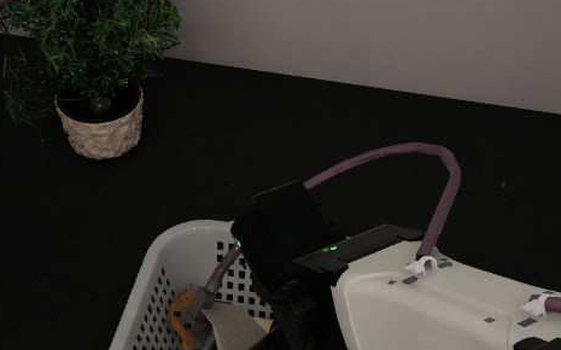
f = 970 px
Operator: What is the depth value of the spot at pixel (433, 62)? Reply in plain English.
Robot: Roughly 1151 mm from the viewpoint.
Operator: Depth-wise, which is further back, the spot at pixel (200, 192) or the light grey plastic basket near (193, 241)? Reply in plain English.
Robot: The spot at pixel (200, 192) is the farther one.
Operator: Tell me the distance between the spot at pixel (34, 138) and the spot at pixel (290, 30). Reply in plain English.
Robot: Somewhere around 323 mm.
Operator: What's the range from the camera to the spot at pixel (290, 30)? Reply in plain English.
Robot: Around 1164 mm.
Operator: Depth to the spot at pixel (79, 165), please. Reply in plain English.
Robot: 1076 mm from the camera.
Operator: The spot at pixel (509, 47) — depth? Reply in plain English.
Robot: I'd say 1114 mm.
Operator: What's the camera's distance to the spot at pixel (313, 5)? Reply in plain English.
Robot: 1132 mm or so.
